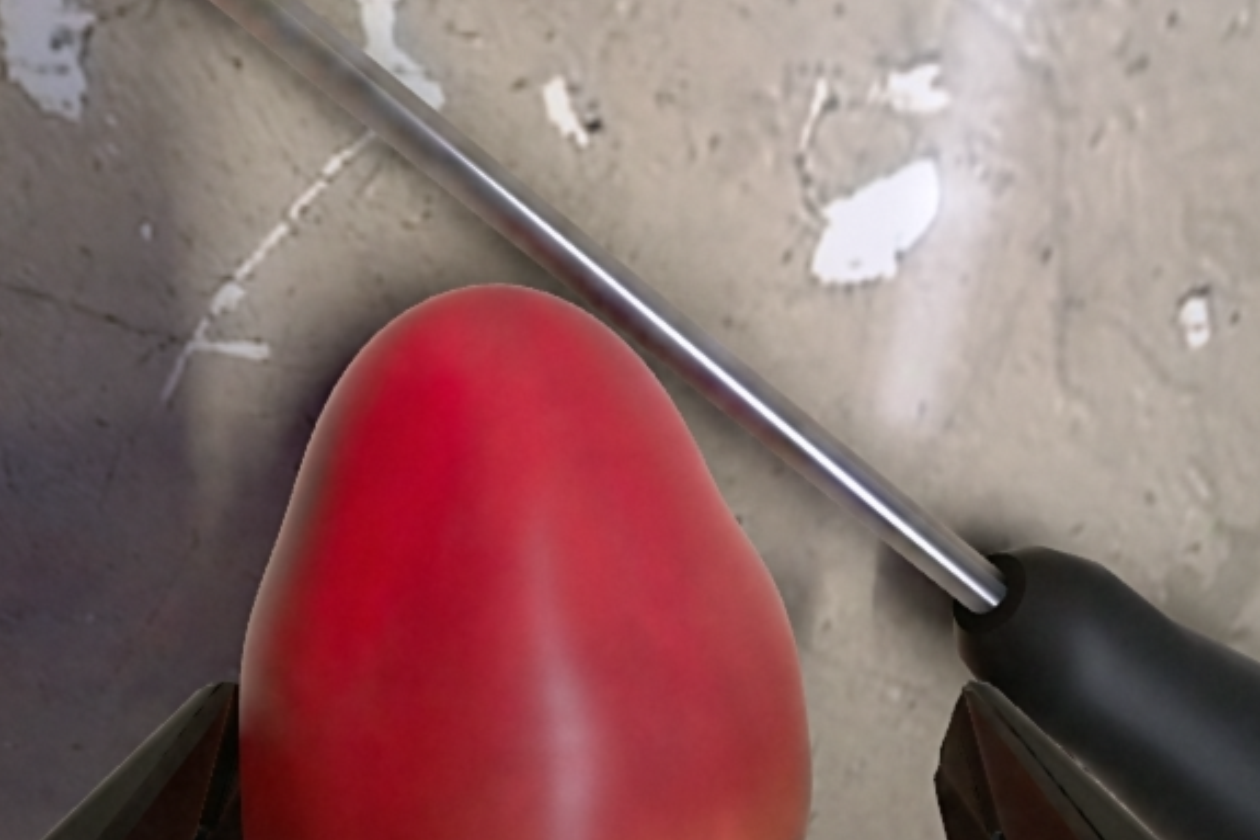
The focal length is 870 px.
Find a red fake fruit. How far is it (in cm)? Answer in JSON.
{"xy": [570, 724], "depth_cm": 6.8}
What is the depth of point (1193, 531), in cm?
11.8
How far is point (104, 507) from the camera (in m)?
0.12
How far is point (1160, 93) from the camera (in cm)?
9.8
